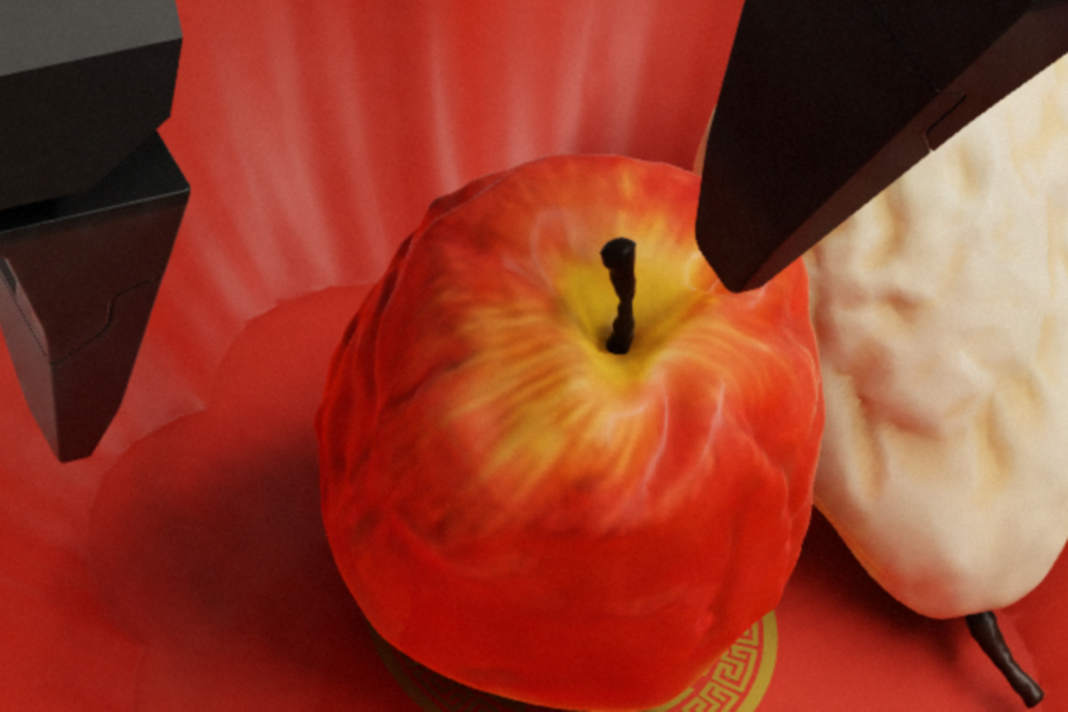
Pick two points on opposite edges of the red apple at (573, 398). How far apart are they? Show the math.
Actual size ~ 7.4 cm
Edge pixels: (523, 701), (614, 154)
Size in the image = sqrt((614 - 523)**2 + (701 - 154)**2) = 555 px
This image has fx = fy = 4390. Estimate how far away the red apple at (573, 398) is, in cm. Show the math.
Distance from the camera = focal length * actual size / size in the image = 4390 * 7.4 / 555 = 58.5 cm
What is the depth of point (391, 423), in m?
0.57
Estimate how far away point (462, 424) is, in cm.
56.1
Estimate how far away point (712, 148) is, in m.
0.53
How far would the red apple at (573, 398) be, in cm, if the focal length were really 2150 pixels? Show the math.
Distance from the camera = focal length * actual size / size in the image = 2150 * 7.4 / 555 = 28.7 cm
